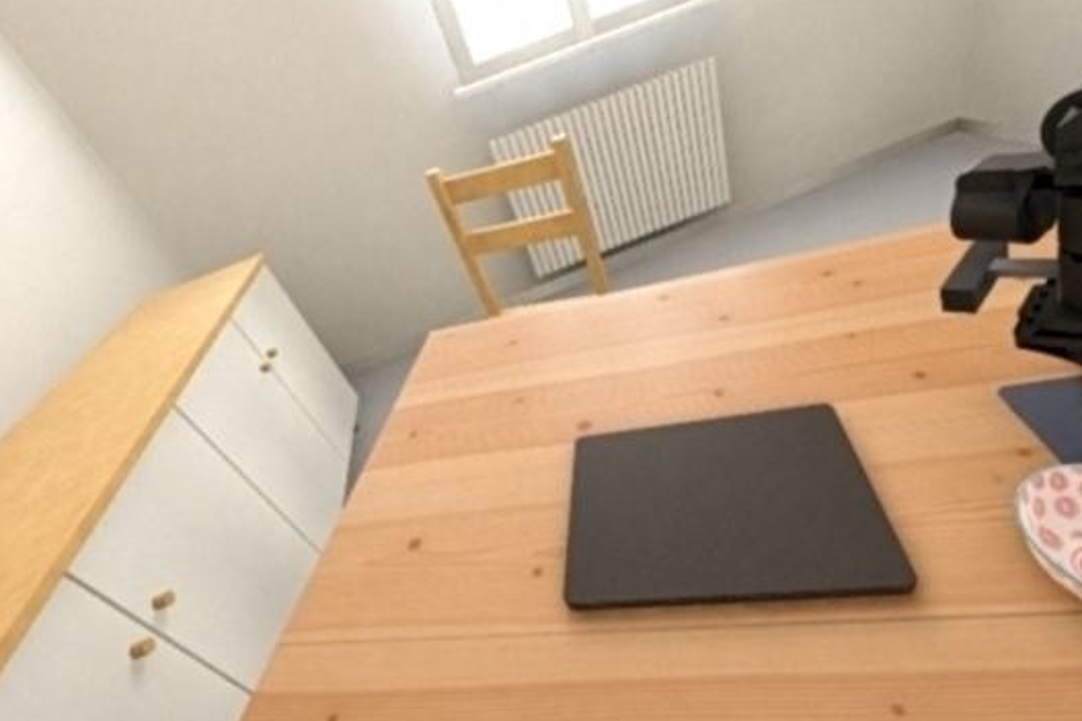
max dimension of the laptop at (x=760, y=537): 30 cm
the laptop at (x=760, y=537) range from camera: 48 cm
